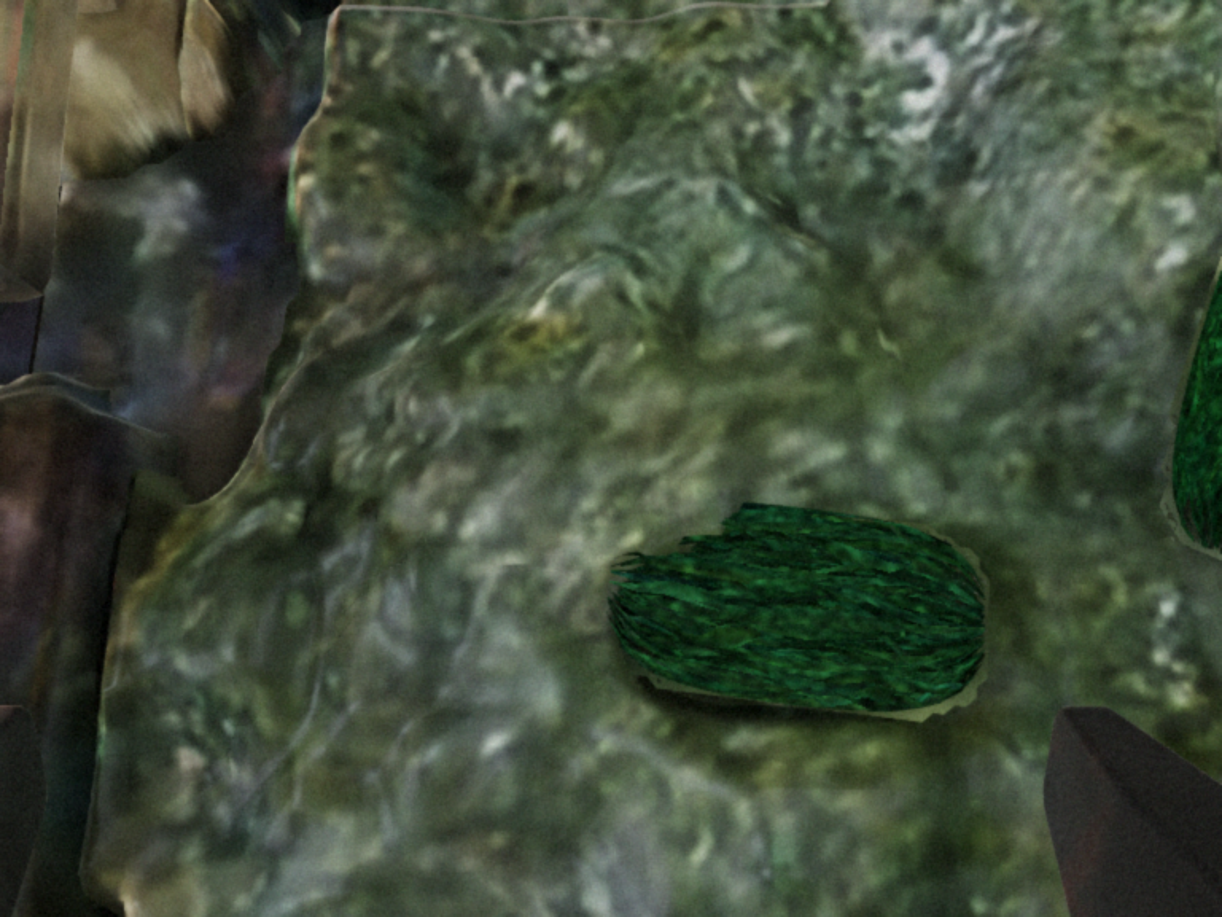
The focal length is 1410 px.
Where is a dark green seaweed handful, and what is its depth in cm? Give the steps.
Location: (896, 612)
Edge pixels: (611, 592), (988, 625)
Span in pixels = √((988 − 611)² + (625 − 592)²) = 378 px
True span ≈ 10.8 cm
Distance from the camera = focal length × true span / span in pixels = 1410 × 10.8 / 378 = 40.3 cm
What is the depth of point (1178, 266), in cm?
46.1
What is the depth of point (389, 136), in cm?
50.1
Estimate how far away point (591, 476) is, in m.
0.409
